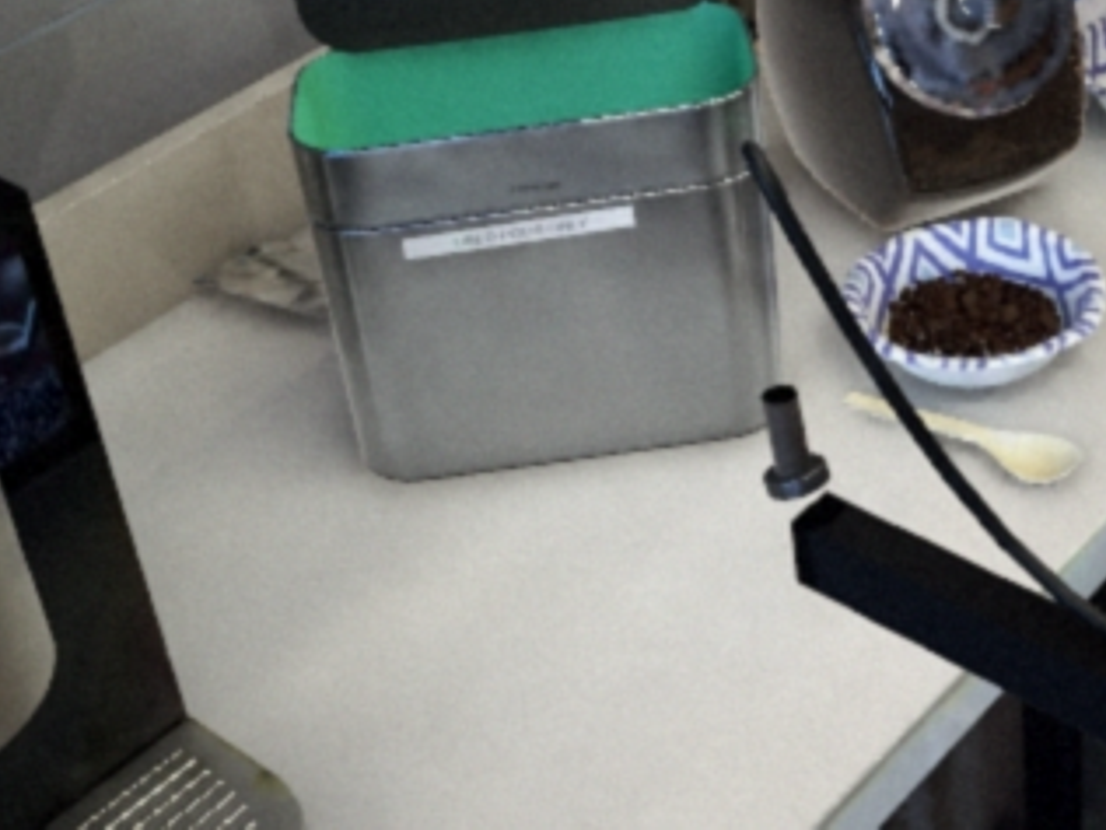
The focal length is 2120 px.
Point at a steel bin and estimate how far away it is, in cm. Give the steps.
Location: (526, 229)
Edge pixels: (294, 166), (762, 101)
Span in the image = sqrt((762 - 294)**2 + (166 - 101)**2) = 472 px
Physical span ~ 24.0 cm
Depth = focal length * physical span / span in the image = 2120 * 24.0 / 472 = 107.8 cm
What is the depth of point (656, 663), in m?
1.040
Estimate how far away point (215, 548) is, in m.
1.148
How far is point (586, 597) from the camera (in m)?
1.086
